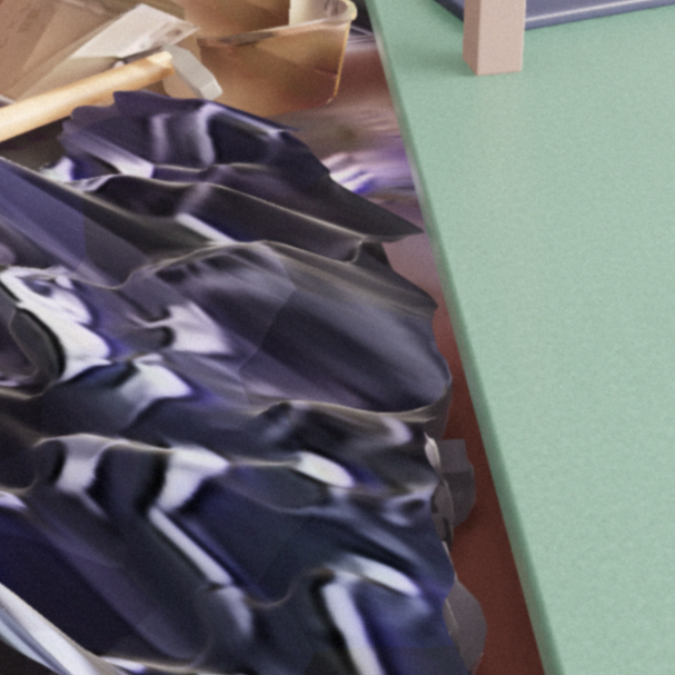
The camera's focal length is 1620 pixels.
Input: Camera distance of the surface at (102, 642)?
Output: 71.8cm
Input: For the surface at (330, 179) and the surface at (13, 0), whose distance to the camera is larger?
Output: The surface at (13, 0)
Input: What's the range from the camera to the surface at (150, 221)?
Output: 97.9cm
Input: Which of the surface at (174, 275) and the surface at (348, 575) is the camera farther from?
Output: The surface at (174, 275)
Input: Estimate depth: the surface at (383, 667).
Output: 66.9cm
